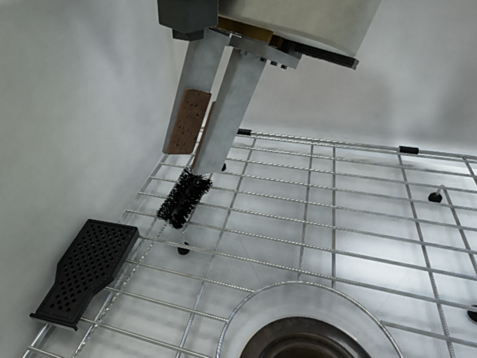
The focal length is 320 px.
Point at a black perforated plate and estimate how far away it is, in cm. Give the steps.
Pixel: (64, 304)
Endpoints: (55, 325), (114, 222)
Span in pixels = √((114 - 55)² + (325 - 222)²) = 119 px
Physical span ≈ 9.2 cm
Distance from the camera = focal length · physical span / span in pixels = 320 · 9.2 / 119 = 24.7 cm
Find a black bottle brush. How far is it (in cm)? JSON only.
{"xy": [191, 188], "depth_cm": 31.6}
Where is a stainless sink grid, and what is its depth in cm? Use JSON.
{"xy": [473, 312], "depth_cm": 24.3}
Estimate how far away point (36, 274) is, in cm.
25.2
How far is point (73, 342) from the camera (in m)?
0.243
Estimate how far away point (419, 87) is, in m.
0.375
